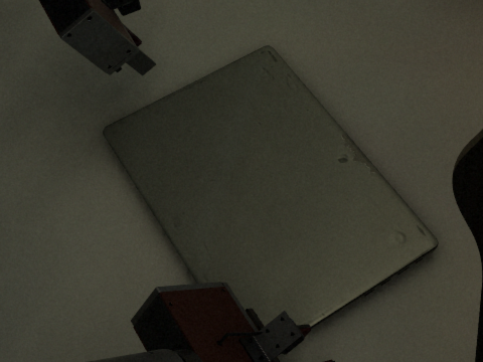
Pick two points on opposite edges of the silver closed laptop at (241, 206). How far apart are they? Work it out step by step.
Actual size: about 24.7 cm
Edge pixels: (175, 249), (351, 137)
Size in pixels = sqrt((351 - 175)^2 + (249 - 137)^2) = 209 px
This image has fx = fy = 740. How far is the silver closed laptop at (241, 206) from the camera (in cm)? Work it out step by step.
Distance from the camera = focal length * actual size / size in pixels = 740 * 24.7 / 209 = 87.5 cm
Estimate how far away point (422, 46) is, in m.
1.010
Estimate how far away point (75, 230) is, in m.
0.857
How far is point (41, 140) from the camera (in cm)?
92.8
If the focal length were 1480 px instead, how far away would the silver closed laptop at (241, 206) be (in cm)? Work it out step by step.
Distance from the camera = focal length * actual size / size in pixels = 1480 * 24.7 / 209 = 174.9 cm
